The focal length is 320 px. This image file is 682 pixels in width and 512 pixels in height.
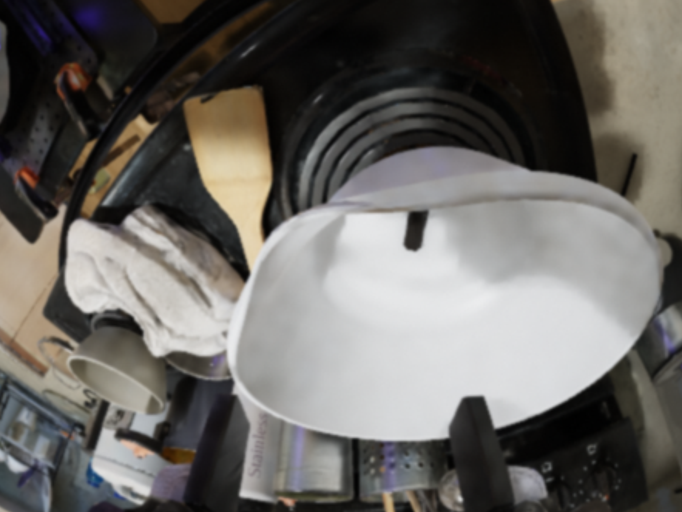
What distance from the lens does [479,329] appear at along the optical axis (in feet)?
0.984

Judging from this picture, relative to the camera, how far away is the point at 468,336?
303mm

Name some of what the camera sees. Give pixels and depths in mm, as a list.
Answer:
- white cloth (179,293): 246 mm
- black curved rail (176,56): 219 mm
- white mixing bowl (412,335): 317 mm

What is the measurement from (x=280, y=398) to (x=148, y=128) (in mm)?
1270

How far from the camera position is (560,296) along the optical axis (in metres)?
0.227

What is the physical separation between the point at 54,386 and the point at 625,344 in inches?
56.24

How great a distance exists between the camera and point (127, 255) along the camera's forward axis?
0.736 ft

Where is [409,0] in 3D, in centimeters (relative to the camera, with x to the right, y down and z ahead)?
(4.4, -17.0, 16.0)

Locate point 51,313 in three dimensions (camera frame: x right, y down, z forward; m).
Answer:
(-0.484, 0.088, 0.368)

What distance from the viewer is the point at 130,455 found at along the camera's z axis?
45.6 centimetres

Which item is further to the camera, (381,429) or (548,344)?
(381,429)

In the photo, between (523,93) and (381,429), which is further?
(381,429)

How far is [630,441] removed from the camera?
255 millimetres

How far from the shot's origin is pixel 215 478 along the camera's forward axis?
6.3cm

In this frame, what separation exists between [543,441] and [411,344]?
0.324 meters

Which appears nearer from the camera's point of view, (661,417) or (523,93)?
(523,93)

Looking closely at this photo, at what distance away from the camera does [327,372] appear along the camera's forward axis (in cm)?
26.4

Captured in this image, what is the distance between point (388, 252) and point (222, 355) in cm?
28.0
